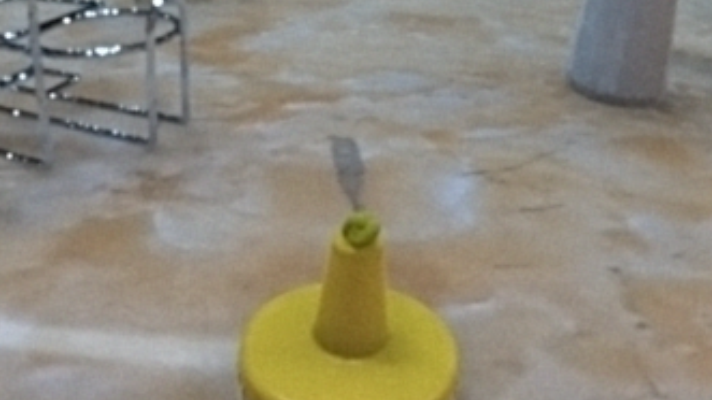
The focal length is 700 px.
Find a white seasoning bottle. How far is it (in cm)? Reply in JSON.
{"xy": [642, 26], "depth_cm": 26.5}
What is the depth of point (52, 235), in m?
0.16
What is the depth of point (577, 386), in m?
0.13
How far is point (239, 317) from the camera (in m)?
0.14
